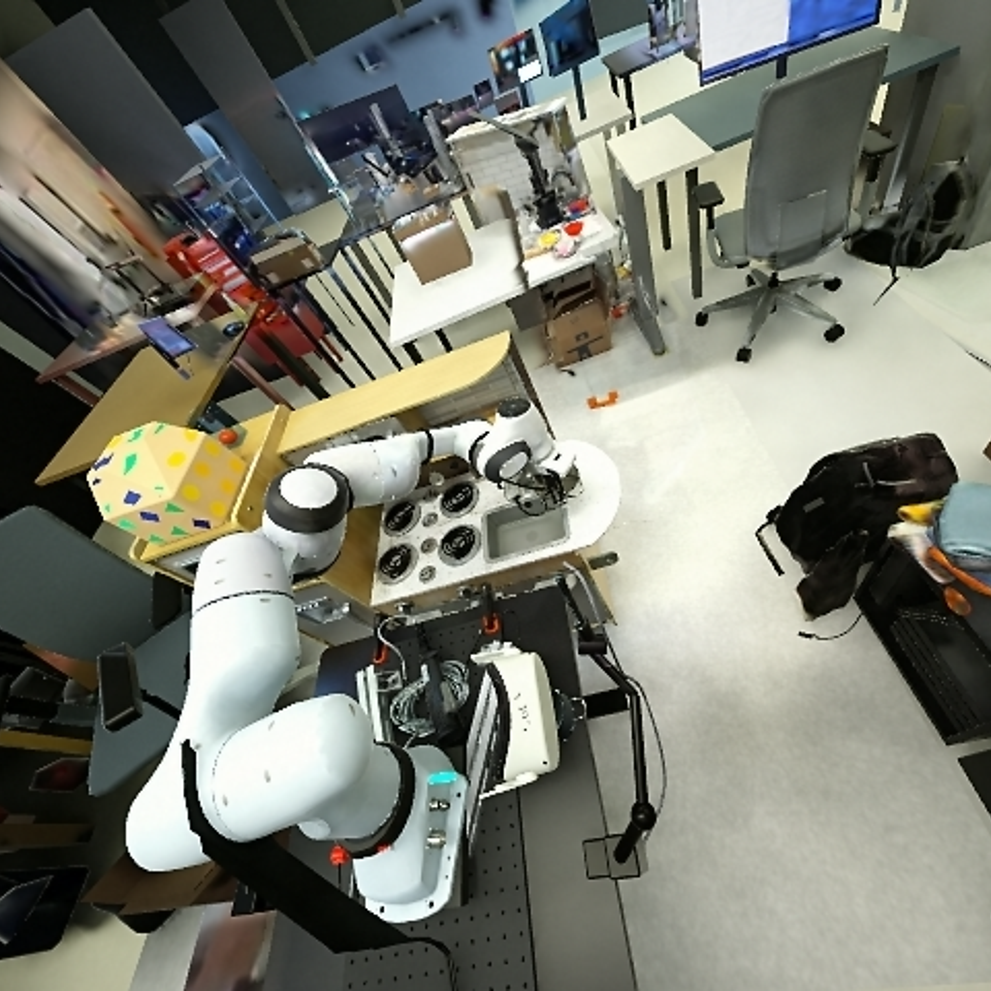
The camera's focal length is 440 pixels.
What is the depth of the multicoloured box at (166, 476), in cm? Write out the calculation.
Actual size ≈ 24.6 cm
Opposite edges: (137, 536), (190, 429)
Apparent size = √((190 - 137)² + (536 - 429)²) = 119 px
Distance = focal length · actual size / apparent size = 440 · 24.6 / 119 = 91.0 cm
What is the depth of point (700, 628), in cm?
148.2
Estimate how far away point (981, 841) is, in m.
1.022
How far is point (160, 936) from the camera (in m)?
1.460
